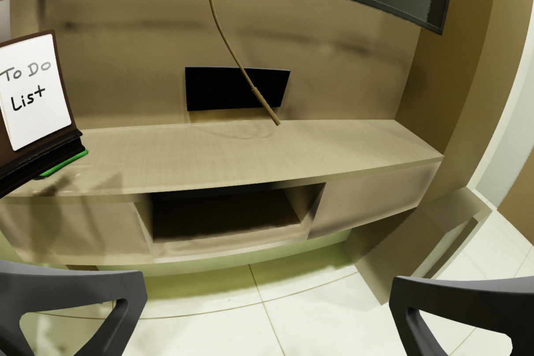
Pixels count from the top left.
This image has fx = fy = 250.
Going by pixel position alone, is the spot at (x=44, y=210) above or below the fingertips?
Above

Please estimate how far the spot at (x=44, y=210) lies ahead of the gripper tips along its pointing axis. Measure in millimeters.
190 millimeters

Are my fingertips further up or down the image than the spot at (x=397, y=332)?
Up

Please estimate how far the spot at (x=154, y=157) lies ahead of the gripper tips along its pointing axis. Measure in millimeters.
328 millimeters

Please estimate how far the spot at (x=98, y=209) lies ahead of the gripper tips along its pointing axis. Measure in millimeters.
234 millimeters

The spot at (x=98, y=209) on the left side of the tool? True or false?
True

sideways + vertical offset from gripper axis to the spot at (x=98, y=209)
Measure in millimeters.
Left 287 millimeters, then down 42 millimeters

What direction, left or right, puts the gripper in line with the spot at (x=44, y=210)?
Left

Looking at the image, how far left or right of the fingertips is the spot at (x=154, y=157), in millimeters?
Left 226 millimeters

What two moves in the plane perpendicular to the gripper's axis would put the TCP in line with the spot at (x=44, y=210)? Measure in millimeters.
Left 393 millimeters, then down 49 millimeters

